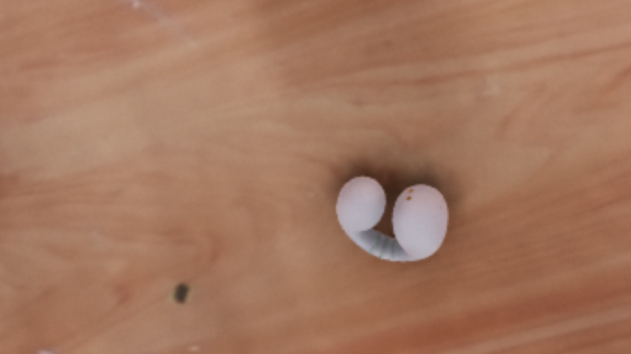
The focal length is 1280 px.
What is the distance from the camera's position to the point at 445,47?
0.306m

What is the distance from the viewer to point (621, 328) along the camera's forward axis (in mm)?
334

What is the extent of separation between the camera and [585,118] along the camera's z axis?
1.020 ft

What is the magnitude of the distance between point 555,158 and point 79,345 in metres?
0.137

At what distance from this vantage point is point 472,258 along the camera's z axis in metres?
0.329

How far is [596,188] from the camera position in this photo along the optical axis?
1.045 ft

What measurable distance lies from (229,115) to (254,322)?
0.060 m

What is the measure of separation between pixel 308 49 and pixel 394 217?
0.046 m

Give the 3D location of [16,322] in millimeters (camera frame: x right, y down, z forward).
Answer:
(-81, 40, 348)

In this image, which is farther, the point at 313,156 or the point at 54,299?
the point at 54,299

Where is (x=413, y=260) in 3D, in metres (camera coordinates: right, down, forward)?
(0.024, 0.021, 0.321)

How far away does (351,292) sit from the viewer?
33.6 cm

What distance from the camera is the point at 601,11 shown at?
0.300 meters

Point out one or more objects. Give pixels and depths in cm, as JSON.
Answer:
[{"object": "white wireless earbud", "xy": [426, 222], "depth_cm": 30.8}]

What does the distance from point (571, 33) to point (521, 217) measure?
0.049 m

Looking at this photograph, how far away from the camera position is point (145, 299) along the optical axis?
0.342 m

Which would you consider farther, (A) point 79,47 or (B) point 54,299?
(B) point 54,299
